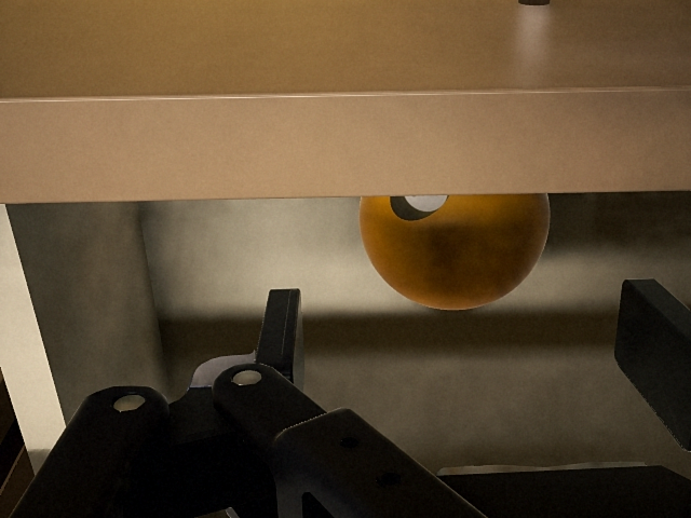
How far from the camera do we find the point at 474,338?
0.952 ft

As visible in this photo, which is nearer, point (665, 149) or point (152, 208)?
point (665, 149)

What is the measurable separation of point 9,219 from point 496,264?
0.428 ft

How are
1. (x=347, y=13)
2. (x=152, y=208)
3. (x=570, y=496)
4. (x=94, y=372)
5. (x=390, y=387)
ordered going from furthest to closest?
(x=390, y=387) → (x=152, y=208) → (x=94, y=372) → (x=347, y=13) → (x=570, y=496)

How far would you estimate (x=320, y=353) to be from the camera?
0.292 metres

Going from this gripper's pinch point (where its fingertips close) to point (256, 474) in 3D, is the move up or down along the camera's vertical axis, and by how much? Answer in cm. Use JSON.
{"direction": "down", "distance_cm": 2.4}

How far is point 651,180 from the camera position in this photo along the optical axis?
12.5cm

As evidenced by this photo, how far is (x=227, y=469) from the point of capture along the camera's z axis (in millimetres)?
115

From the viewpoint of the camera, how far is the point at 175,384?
299 mm

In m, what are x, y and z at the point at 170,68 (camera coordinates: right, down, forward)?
(-0.032, -0.035, 0.131)

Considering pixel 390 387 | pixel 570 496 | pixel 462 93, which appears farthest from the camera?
pixel 390 387

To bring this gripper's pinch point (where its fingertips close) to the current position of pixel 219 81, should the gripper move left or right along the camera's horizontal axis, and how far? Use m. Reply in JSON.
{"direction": "left", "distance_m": 0.048}

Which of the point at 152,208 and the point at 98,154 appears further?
the point at 152,208

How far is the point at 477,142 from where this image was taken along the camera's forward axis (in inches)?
4.75

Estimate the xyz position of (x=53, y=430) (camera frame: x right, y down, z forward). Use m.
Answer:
(-0.077, 0.045, 0.186)

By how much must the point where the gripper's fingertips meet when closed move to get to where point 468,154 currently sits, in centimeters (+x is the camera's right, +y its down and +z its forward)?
(-0.5, -3.0, -5.0)

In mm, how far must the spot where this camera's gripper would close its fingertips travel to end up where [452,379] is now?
136

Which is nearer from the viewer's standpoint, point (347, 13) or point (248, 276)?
point (347, 13)

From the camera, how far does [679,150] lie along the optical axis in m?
0.122

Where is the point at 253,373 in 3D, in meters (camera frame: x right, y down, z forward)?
(-0.015, 0.019, 0.118)

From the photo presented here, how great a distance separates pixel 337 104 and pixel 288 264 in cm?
15.8

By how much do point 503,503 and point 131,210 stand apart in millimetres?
191

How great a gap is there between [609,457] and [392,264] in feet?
0.581

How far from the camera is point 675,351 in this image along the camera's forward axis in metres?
0.136

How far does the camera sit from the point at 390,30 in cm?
15.7

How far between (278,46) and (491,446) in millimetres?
232

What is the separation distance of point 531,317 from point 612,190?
6.56 inches
